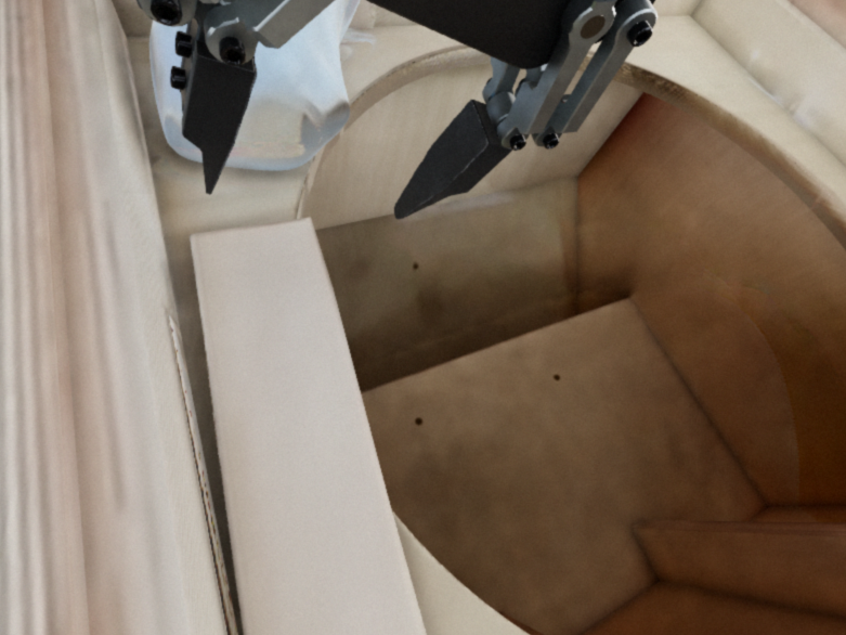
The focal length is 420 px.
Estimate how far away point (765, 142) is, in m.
0.356
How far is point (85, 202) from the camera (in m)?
0.145
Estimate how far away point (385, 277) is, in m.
0.571
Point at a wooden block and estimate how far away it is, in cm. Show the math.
Location: (306, 625)
Edge pixels: (224, 498), (382, 476)
Apparent size = √((382 - 224)² + (498 - 476)²) = 160 px
True size ≈ 5.4 cm
Depth = focal length × true size / apparent size = 420 × 5.4 / 160 = 14.2 cm
